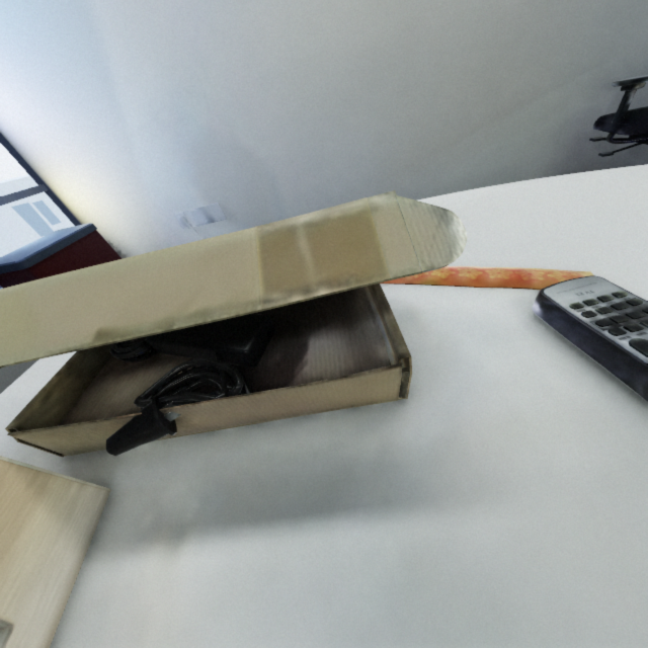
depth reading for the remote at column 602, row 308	0.16 metres
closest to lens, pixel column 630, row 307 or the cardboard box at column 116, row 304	the cardboard box at column 116, row 304
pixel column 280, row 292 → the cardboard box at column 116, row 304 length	0.07 metres
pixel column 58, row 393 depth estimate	0.17 metres
